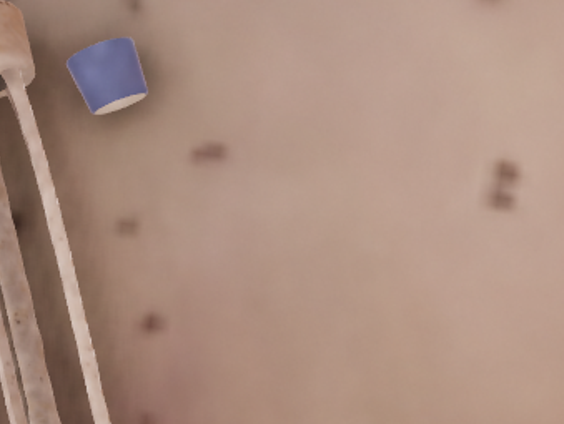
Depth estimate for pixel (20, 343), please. 0.211 metres
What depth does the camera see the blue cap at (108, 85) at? 0.220 metres
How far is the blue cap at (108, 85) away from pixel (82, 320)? 0.063 metres
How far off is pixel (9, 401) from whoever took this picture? 0.195 metres
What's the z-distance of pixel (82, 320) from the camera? 0.208 metres
